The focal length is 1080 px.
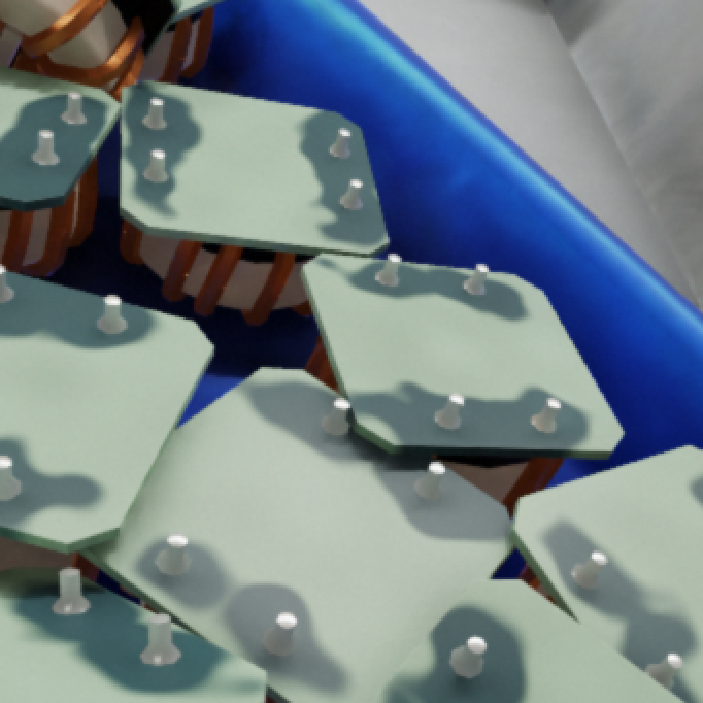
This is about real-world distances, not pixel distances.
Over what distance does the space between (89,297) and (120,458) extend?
2.6 centimetres

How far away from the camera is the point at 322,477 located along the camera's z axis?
0.382 feet

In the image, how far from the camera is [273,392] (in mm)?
124

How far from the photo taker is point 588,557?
114 mm

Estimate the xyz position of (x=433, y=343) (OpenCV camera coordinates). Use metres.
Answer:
(0.010, -0.001, 0.136)

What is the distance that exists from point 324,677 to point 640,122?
16.4 cm

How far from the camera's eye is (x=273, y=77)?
7.83 inches

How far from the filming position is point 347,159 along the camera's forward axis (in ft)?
0.542

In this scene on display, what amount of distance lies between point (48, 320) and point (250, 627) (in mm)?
44

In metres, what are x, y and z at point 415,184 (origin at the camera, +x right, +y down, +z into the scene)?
(0.011, -0.027, 0.178)

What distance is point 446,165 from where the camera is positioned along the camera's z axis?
0.577 ft

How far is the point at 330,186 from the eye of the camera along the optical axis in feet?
0.521

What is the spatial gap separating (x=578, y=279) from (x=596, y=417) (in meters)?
0.032

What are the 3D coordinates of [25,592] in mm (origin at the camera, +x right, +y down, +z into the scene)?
(-30, 22, 101)

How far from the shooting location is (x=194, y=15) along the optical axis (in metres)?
0.195

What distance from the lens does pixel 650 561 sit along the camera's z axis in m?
0.116

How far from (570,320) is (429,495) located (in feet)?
0.169
